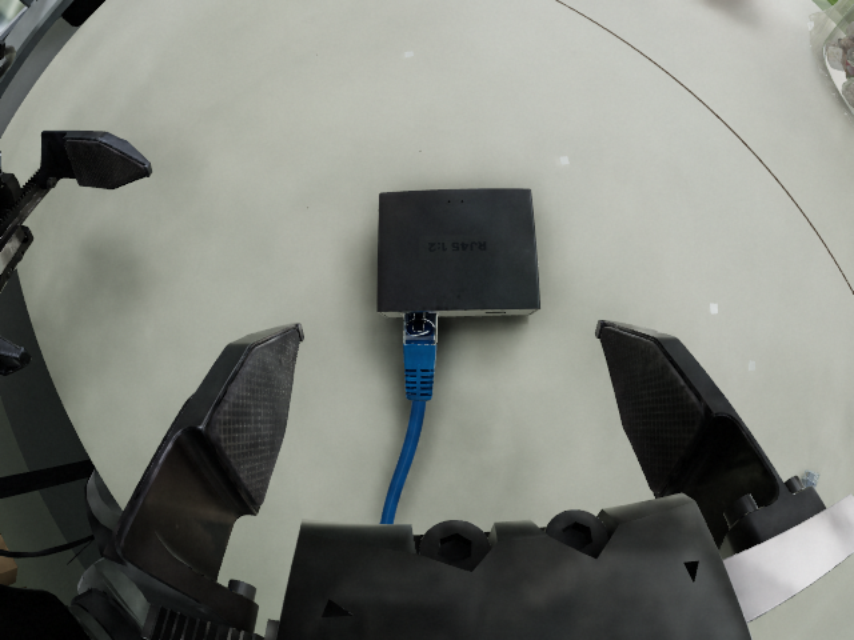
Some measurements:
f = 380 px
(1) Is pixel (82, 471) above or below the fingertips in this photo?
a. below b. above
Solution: a
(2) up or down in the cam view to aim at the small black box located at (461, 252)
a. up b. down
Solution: a
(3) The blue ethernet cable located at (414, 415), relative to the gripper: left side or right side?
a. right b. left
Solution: b
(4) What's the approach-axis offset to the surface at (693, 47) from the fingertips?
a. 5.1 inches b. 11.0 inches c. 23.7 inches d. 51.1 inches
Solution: a
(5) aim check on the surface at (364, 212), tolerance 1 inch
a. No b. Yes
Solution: a
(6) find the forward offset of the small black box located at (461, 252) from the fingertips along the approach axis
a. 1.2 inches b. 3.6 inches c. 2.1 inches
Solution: a
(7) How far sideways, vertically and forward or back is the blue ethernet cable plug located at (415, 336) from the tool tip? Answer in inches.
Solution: Left 0.5 inches; down 0.7 inches; forward 0.9 inches.
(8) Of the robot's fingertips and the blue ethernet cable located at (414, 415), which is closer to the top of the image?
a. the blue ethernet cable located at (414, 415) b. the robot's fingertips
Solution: b
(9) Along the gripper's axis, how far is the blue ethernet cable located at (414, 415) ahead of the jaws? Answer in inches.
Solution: 0.3 inches.
